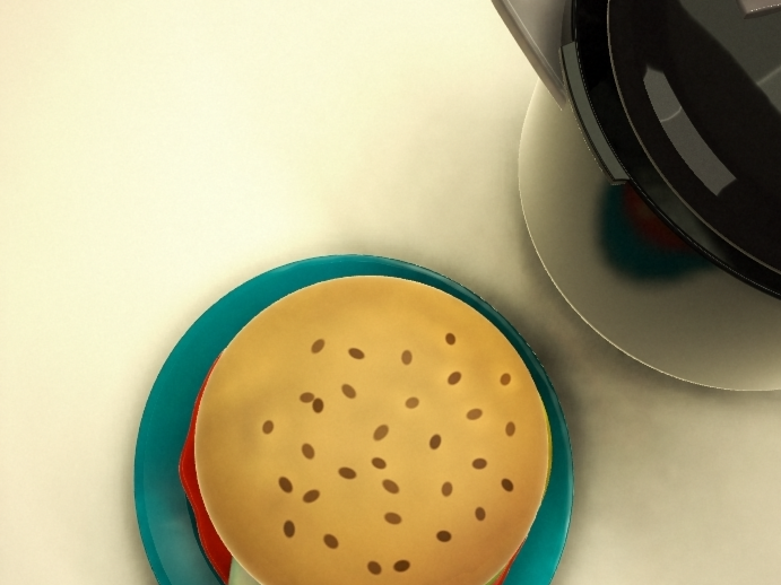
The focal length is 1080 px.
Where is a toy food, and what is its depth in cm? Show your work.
Location: (451, 464)
Endpoints: (195, 431), (546, 431)
Size in the image = 546 − 195 = 351 px
Real size ≈ 6.4 cm
Depth = focal length × real size ÷ size in the image = 1080 × 6.4 ÷ 351 = 19.7 cm
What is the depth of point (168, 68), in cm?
28.2
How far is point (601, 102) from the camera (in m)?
0.290
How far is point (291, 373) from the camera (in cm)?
19.4
